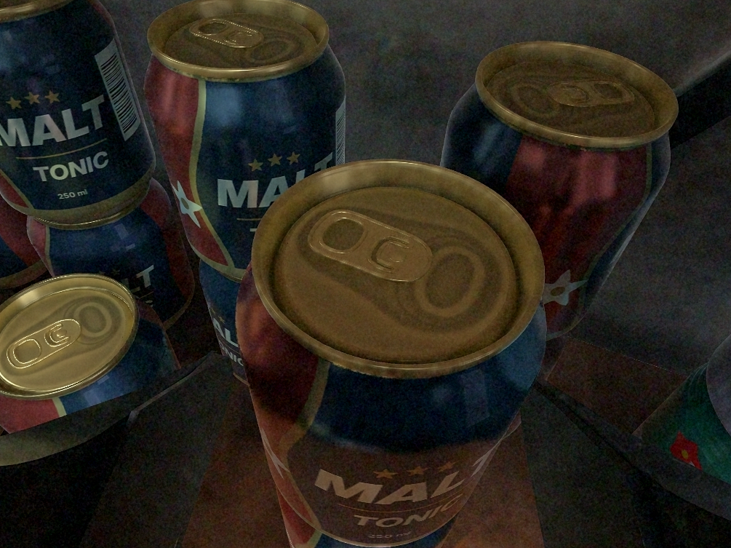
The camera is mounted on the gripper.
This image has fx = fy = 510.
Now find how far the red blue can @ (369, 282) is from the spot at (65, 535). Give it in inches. 2.5 inches
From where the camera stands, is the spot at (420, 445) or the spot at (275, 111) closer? The spot at (420, 445)
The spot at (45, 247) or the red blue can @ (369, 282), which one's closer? The red blue can @ (369, 282)
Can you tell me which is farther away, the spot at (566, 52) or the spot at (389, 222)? The spot at (566, 52)
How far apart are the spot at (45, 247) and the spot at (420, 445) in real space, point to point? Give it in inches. 8.3 inches
